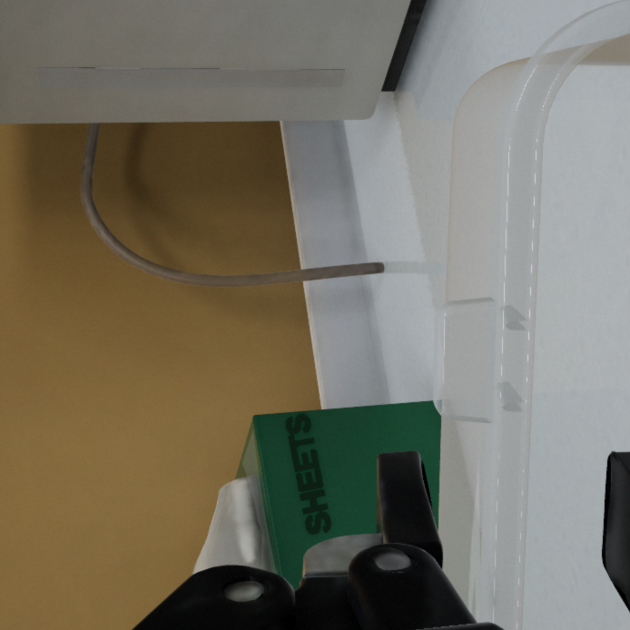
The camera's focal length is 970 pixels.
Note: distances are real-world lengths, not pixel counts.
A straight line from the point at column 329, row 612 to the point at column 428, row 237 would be 19 inches long.
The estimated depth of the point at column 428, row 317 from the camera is 23 inches.
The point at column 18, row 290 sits 27 inches from the camera.
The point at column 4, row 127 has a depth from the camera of 30 inches.
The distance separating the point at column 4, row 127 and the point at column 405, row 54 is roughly 13 inches.
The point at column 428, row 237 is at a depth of 23 inches.
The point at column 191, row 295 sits 28 inches from the camera.
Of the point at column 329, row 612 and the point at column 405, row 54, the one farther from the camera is the point at column 405, row 54.
